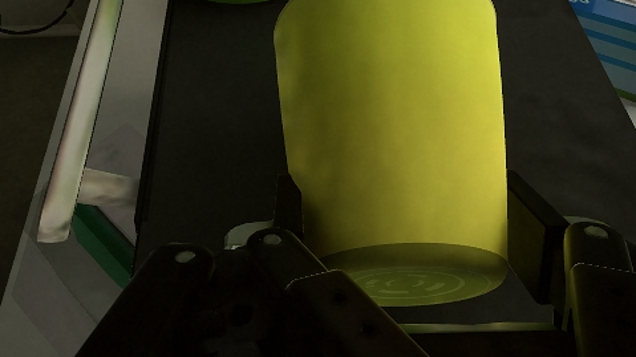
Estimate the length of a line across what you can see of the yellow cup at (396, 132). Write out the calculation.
Real span ~ 6.2 cm
Edge pixels: (284, 141), (504, 124)
Span in pixels = sqrt((504 - 284)**2 + (141 - 124)**2) = 221 px
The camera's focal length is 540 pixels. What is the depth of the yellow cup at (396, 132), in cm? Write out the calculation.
Depth = focal length * real span / span in pixels = 540 * 6.2 / 221 = 15.1 cm
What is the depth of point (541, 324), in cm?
9.8
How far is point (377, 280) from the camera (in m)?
0.144
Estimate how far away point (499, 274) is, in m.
0.135
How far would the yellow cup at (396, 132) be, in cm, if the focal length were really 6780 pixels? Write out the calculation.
Depth = focal length * real span / span in pixels = 6780 * 6.2 / 221 = 190.2 cm
